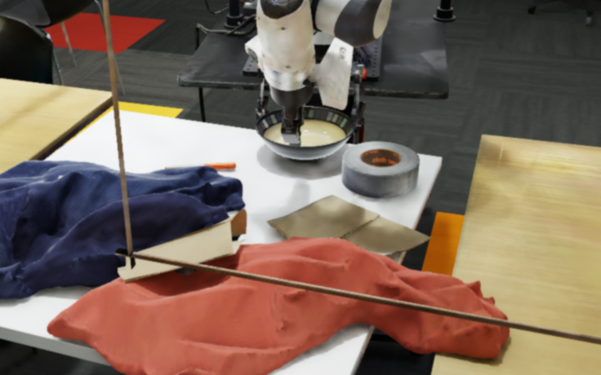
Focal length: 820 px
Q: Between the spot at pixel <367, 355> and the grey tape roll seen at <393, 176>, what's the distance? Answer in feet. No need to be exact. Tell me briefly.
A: Close to 3 feet.
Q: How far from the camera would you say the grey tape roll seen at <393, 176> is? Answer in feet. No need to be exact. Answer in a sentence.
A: The grey tape roll seen at <393, 176> sits about 5 feet away.
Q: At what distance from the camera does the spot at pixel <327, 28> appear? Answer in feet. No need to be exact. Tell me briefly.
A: Maybe 4 feet.
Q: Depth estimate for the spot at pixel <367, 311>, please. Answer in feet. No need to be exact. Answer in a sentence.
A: The spot at pixel <367, 311> sits about 4 feet away.
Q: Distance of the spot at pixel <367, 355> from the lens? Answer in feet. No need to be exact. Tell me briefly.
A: About 7 feet from the camera.
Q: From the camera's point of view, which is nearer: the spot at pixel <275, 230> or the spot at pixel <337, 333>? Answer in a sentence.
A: The spot at pixel <337, 333> is nearer the lens.
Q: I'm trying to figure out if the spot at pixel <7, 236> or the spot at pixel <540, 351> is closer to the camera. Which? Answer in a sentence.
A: That's the spot at pixel <540, 351>.
